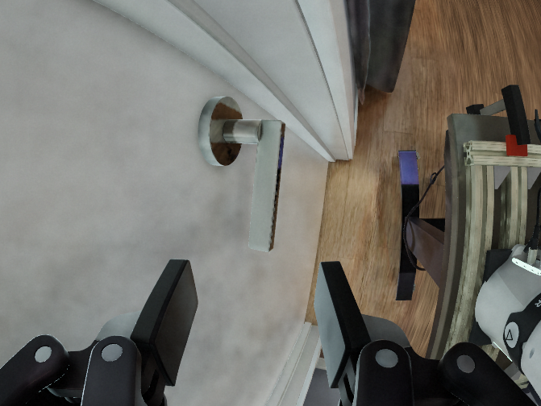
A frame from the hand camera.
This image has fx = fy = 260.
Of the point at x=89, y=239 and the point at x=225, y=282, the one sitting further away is the point at x=225, y=282.
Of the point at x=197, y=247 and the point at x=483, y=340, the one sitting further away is the point at x=483, y=340.
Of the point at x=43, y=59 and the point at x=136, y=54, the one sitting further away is the point at x=136, y=54.
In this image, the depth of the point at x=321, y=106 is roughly 13.5 inches.
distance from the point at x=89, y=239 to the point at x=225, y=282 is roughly 7.9 inches
